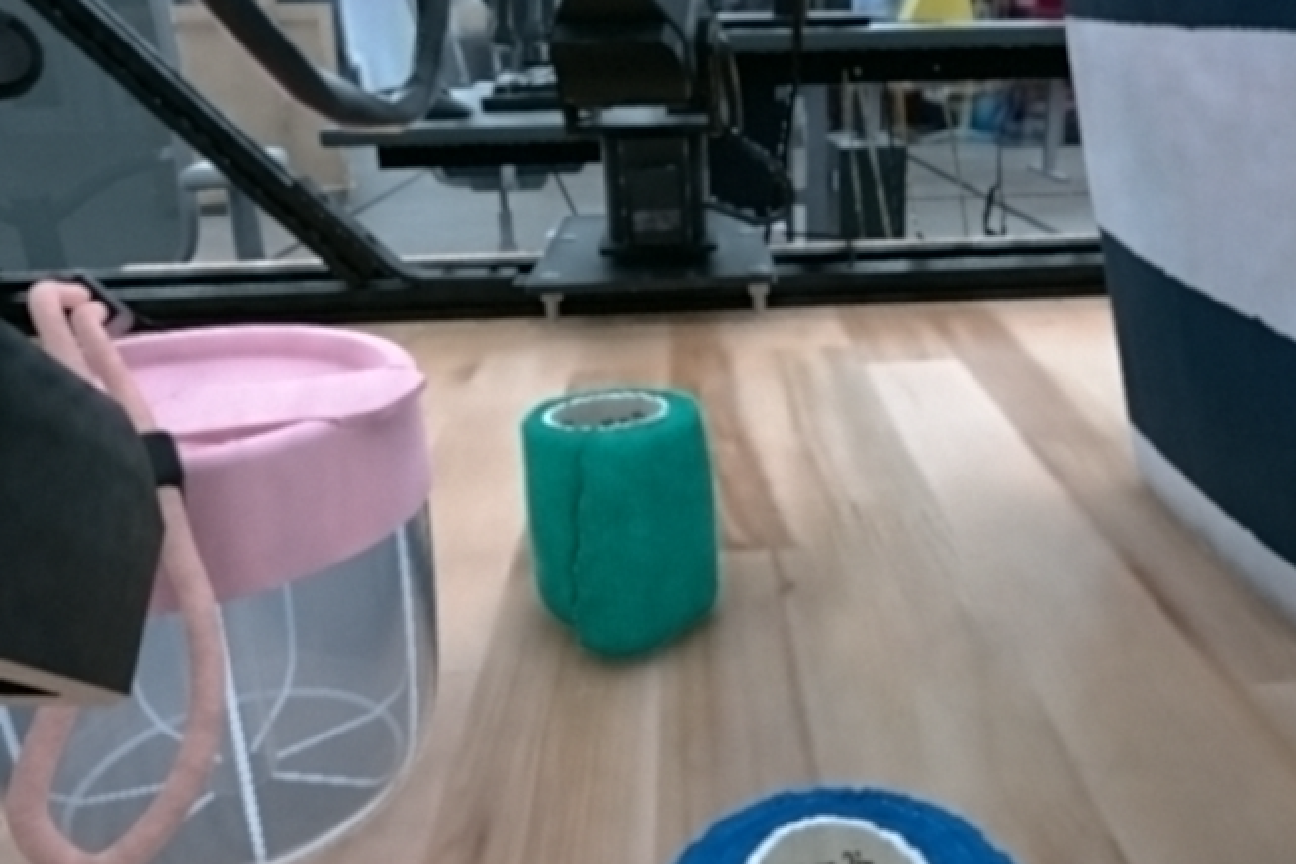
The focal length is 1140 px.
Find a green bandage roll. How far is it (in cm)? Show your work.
Position in the image: (622, 592)
Edges: (609, 389), (636, 656)
Apparent size = sqrt((636 - 609)^2 + (656 - 389)^2) = 268 px
Real size ≈ 7.0 cm
Distance = focal length * real size / apparent size = 1140 * 7.0 / 268 = 29.8 cm
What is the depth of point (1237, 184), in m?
0.244
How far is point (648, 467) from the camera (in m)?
0.276
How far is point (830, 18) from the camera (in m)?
1.114
